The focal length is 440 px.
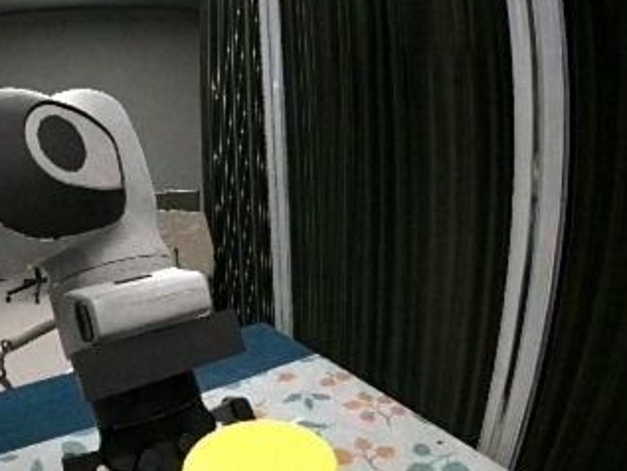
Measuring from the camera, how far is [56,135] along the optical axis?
0.603ft

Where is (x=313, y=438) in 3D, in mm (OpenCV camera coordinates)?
(0, 41, 82)

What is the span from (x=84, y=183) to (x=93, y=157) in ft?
0.070

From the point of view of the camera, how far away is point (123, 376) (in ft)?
0.617

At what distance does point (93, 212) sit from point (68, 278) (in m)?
0.057

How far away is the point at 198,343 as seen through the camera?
0.216 meters

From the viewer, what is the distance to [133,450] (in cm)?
23.3

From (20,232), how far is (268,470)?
0.161 metres

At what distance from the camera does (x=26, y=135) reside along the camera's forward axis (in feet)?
0.544

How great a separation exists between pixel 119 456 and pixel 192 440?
0.049m

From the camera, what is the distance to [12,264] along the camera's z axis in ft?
0.590

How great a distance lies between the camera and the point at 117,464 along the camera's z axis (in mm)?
224

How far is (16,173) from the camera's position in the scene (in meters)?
0.159

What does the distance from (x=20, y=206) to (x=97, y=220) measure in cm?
5.2

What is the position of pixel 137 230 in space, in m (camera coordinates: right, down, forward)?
(-0.108, -0.006, 0.257)

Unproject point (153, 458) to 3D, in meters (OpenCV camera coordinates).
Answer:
(-0.098, 0.134, 0.231)

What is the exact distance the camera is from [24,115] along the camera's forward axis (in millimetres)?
166
